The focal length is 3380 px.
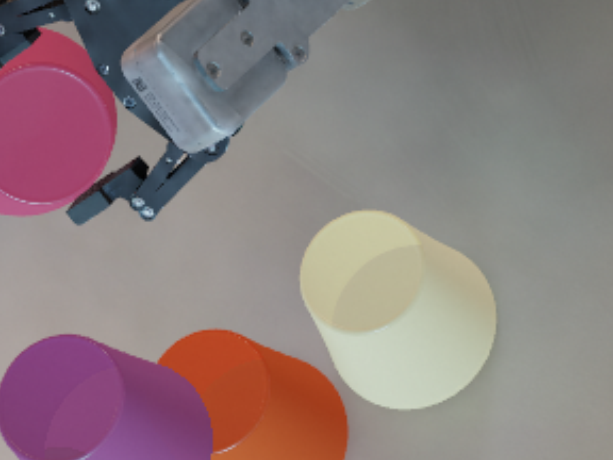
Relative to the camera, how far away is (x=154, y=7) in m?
1.262

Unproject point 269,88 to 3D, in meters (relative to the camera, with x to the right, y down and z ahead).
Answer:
(-0.013, -0.048, 1.140)

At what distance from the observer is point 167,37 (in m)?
1.120

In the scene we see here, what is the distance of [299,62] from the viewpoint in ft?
3.762

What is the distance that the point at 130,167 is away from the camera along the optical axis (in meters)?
1.303

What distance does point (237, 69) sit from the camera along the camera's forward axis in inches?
44.48

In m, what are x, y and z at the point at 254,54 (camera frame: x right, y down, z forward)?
(-0.018, -0.059, 1.136)

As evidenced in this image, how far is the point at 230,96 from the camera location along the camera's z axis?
1129 mm

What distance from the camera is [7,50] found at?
1.294 m

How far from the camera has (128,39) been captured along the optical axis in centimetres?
127.0
